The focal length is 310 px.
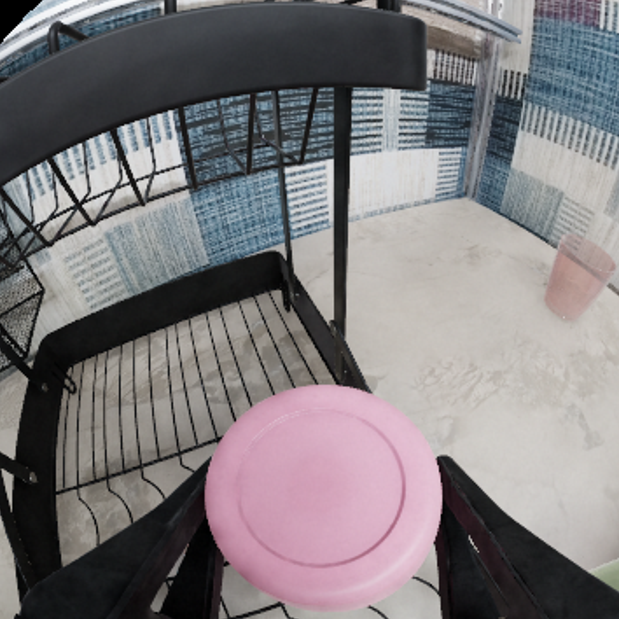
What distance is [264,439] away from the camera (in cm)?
7.3

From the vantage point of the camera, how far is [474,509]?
5.6 cm

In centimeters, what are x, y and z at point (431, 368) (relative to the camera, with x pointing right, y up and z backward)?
(11.4, -5.5, -27.4)

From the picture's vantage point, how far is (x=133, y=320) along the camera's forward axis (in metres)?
0.291

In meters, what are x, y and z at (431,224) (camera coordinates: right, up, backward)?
(0.200, 0.146, -0.483)

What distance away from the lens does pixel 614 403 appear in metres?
0.206

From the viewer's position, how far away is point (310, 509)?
2.33 inches

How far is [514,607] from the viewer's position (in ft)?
0.094

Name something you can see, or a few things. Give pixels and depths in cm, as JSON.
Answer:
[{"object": "clear pink cup", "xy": [577, 275], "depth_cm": 25.5}, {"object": "black dish rack", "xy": [194, 74], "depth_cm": 3.8}, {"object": "opaque pink cup", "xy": [296, 514], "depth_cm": 5.8}]

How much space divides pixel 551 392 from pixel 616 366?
0.431 feet

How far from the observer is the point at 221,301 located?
1.070ft

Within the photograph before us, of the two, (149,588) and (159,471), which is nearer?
(149,588)

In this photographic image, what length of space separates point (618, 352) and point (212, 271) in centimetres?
49.7

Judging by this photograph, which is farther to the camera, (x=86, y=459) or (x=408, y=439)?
(x=86, y=459)

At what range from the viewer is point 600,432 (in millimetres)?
189

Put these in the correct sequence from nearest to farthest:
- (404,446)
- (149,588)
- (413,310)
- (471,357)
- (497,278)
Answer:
(149,588) < (404,446) < (471,357) < (413,310) < (497,278)

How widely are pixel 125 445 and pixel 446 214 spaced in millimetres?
587

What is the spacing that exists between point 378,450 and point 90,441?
30.7cm
